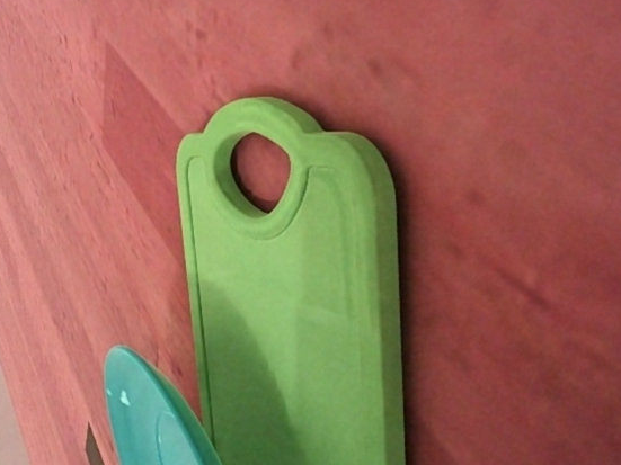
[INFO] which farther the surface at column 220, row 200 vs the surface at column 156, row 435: The surface at column 156, row 435.
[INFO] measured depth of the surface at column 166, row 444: 18.2 cm.
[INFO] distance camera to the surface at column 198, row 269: 18.4 cm.
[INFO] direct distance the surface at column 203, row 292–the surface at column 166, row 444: 4.7 cm.
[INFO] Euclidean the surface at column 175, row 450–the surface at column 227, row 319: 4.2 cm.
